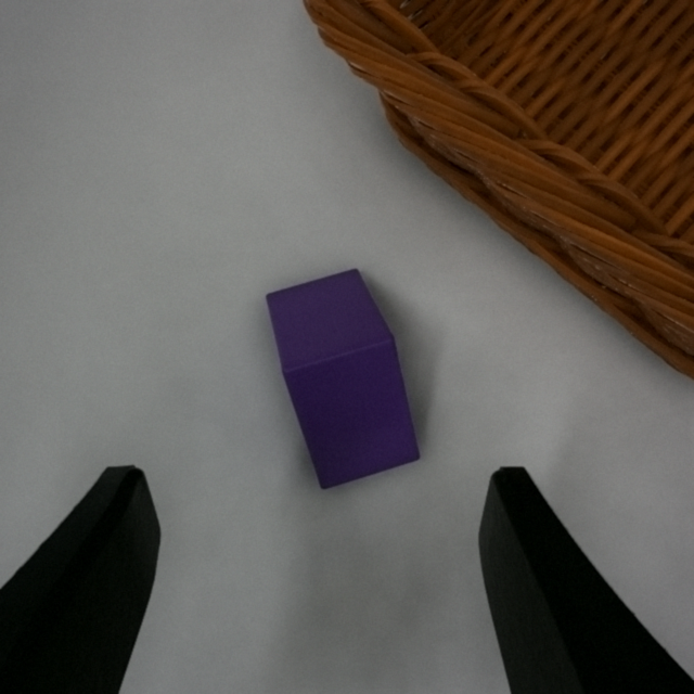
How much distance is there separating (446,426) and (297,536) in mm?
51

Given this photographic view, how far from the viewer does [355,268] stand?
0.168m

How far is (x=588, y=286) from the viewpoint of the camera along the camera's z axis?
0.504 ft

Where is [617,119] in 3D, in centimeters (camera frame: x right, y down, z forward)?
(8.3, -7.0, 17.3)

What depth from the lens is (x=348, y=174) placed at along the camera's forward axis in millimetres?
177

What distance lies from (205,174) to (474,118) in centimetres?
9.5

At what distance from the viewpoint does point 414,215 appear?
0.174m

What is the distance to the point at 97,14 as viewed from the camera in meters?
0.191

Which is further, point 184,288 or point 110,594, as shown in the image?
point 184,288

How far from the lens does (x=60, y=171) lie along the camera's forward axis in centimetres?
17.7

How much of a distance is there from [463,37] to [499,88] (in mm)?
21

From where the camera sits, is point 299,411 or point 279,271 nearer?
point 299,411

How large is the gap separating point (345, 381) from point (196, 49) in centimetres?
12.7

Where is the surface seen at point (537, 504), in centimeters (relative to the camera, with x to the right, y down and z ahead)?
(3.1, 2.5, 9.1)

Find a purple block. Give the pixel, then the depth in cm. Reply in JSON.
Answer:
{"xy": [361, 363], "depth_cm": 13.9}

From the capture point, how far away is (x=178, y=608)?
0.486ft

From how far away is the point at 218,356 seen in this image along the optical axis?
0.164 meters
